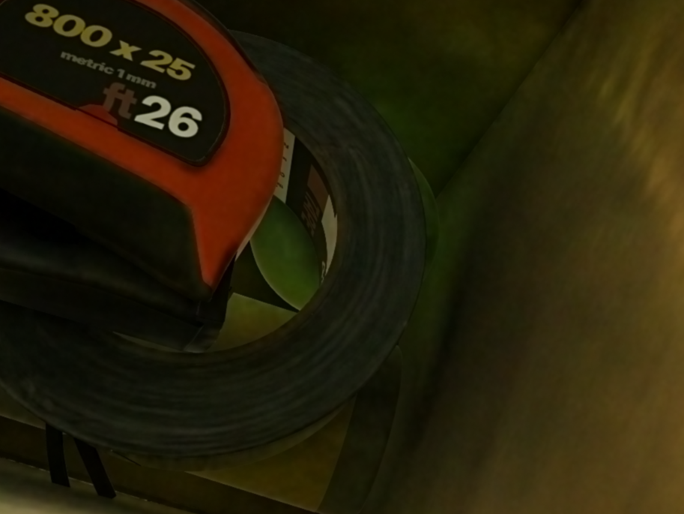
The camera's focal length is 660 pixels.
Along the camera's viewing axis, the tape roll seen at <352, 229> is 7.1 inches out.
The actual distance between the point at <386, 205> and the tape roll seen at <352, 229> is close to 0.5 inches.
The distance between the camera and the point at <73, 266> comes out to 5.2 inches.
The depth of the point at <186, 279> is 5.2 inches.
